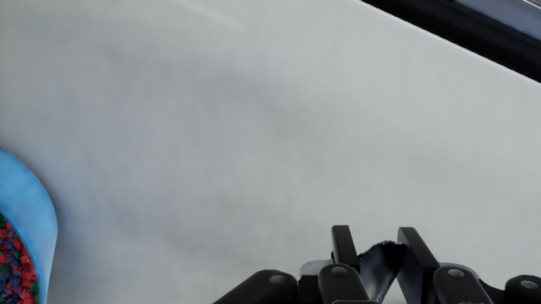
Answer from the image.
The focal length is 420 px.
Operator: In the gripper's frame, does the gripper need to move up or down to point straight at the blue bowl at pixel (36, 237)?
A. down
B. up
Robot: A
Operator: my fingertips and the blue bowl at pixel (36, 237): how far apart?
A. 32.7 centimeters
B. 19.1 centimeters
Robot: B
